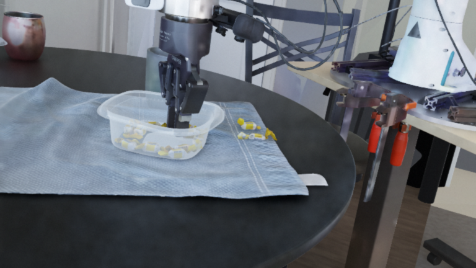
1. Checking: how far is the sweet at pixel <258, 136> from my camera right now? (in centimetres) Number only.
83.3
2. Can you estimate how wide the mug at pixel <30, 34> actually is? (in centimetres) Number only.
9.1
